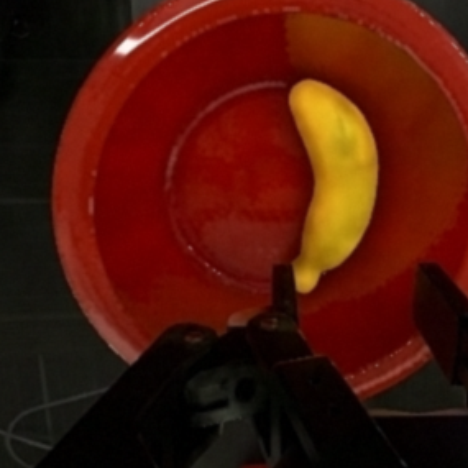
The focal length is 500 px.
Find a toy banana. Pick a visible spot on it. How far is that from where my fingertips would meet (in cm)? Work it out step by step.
Where the fingertips would meet: at (351, 287), depth ≈ 17.0 cm
Toy banana: at (337, 232), depth ≈ 22.0 cm
Forward = object depth − fingertip depth = 22.0 − 17.0 = 5.0 cm
Right of the fingertips ≈ 0.3 cm
Down from the fingertips ≈ -1.6 cm
Total distance = √(forward² + right² + down²) = √(5.0² + 0.3² + (-1.6)²) = 5.3 cm
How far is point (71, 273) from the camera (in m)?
0.185
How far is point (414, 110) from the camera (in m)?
0.202
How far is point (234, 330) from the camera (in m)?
0.129
